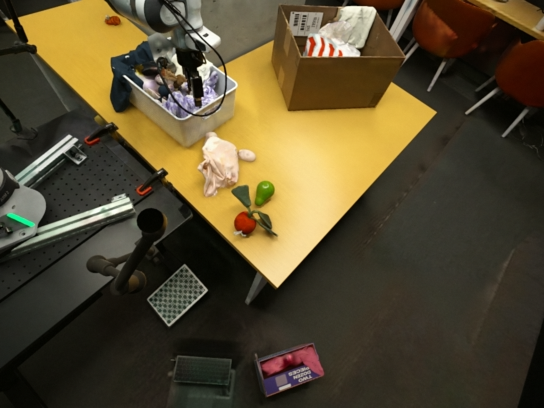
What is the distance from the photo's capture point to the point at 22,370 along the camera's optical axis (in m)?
1.26

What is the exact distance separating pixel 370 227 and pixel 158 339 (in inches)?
57.46

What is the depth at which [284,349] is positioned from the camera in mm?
1467

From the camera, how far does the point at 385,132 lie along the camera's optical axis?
1.29 meters

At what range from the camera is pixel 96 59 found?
1.23 meters

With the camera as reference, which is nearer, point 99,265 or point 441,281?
point 99,265

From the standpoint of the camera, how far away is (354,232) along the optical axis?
187.3 cm

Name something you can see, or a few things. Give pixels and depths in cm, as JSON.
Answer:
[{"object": "chequered board", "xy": [172, 290], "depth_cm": 143.1}, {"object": "round red produce", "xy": [242, 227], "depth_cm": 88.7}, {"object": "white cloth", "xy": [353, 26], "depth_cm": 128.9}, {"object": "dark navy cloth", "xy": [119, 85], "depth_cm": 102.1}, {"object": "white basket", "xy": [187, 132], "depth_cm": 99.9}, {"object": "brown cardboard box", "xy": [350, 84], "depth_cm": 119.6}]

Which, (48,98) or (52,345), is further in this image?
(48,98)

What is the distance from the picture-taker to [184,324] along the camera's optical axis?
144.8 cm

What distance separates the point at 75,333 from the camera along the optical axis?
53.39 inches

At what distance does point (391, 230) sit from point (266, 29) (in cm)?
148.0

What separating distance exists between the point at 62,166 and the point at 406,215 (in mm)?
2009

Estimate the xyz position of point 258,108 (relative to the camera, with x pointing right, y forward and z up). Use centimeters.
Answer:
(-6.1, 124.0, 43.4)

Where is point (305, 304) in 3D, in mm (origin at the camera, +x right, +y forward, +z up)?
(193, 1595, -582)

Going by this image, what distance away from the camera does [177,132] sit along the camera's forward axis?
40.05 inches

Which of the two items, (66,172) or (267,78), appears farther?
(267,78)

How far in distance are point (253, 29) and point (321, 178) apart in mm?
840
